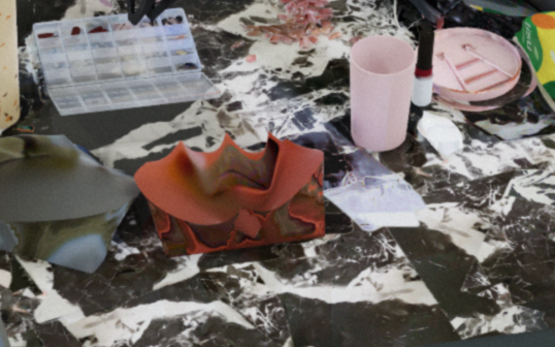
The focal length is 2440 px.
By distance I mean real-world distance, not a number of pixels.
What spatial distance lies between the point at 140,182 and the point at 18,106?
0.246 m

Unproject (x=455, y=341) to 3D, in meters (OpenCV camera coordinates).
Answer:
(0.201, 0.189, 2.754)

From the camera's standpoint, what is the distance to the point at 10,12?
114.98 inches

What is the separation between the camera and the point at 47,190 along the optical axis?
2852 mm

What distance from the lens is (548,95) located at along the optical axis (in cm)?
308.3

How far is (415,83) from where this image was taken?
306.0 centimetres

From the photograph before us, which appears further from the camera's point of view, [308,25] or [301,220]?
[308,25]

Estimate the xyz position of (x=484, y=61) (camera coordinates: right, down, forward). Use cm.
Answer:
(26.7, -14.4, 314.2)

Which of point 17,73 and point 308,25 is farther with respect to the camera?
point 308,25

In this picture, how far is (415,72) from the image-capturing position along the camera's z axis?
10.029 ft

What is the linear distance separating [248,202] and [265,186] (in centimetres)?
3.8

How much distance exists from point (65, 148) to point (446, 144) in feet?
1.539

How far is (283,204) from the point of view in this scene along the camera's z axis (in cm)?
284.2

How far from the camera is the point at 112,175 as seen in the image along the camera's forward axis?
290.6cm

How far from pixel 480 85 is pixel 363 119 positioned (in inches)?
8.07

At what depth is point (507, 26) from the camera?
10.427 feet
